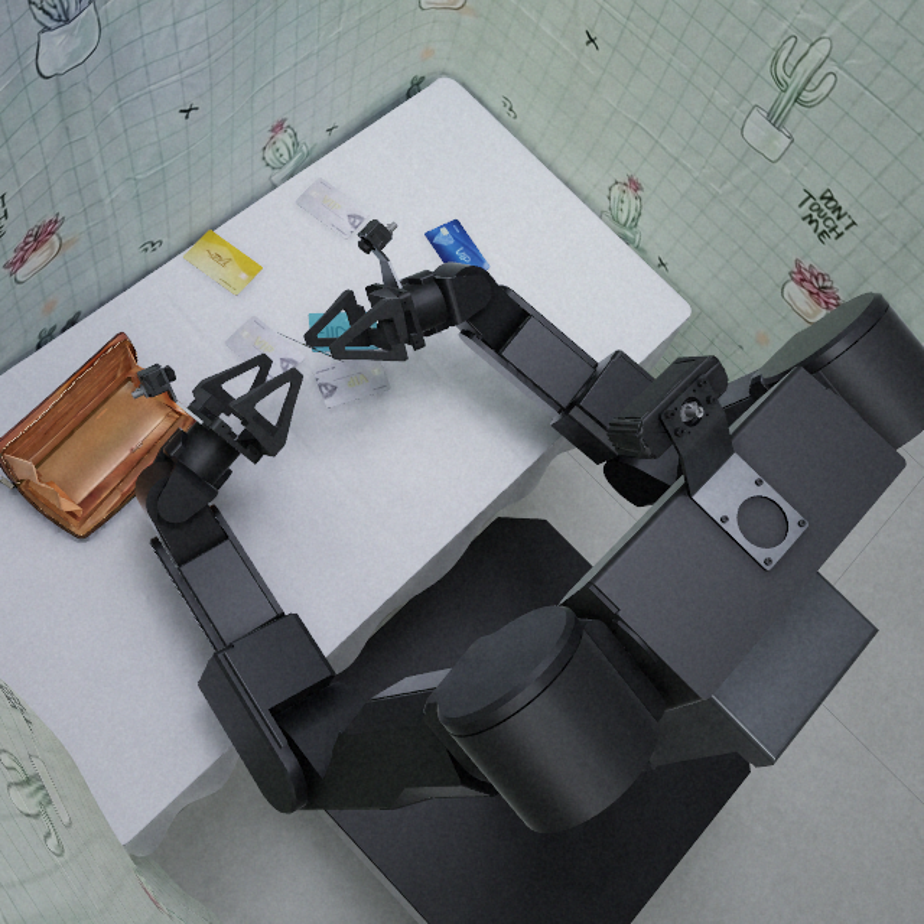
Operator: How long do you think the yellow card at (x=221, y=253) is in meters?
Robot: approx. 0.08 metres
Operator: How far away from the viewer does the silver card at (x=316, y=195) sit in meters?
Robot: approx. 1.33 metres
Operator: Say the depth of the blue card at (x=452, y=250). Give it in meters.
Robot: approx. 1.34 metres
